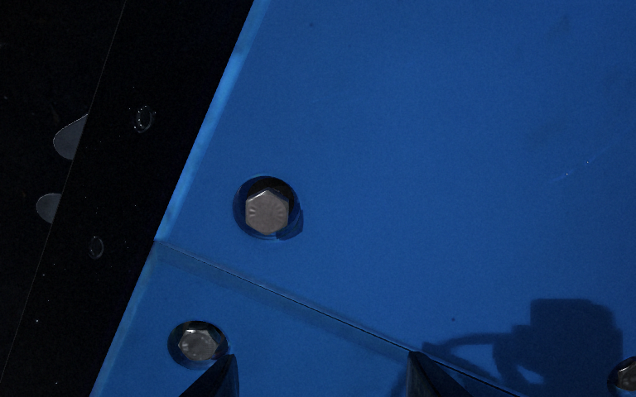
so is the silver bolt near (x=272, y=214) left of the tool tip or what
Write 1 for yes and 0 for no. 1
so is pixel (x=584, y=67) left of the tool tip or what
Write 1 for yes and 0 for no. 0
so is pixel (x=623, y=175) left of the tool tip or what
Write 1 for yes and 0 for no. 0
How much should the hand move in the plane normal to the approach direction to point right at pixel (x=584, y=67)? To center pixel (x=584, y=67) on the tool axis, the gripper moves 146 millimeters to the right and 80 millimeters up.
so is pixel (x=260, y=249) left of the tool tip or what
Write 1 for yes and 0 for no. 1
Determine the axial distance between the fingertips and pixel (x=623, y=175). Still 129 millimeters.
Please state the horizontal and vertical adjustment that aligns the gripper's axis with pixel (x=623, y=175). Shift 183 millimeters to the right and 19 millimeters up.
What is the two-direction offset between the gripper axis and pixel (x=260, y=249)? In the gripper frame, pointing the fingers straight at pixel (x=260, y=249) calls for a shift of 34 millimeters to the left and 26 millimeters down.
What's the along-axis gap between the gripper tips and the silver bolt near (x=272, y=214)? Approximately 113 millimeters.
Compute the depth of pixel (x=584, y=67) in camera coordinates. Around 190 millimeters.
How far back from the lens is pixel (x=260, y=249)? 215 millimeters, roughly.
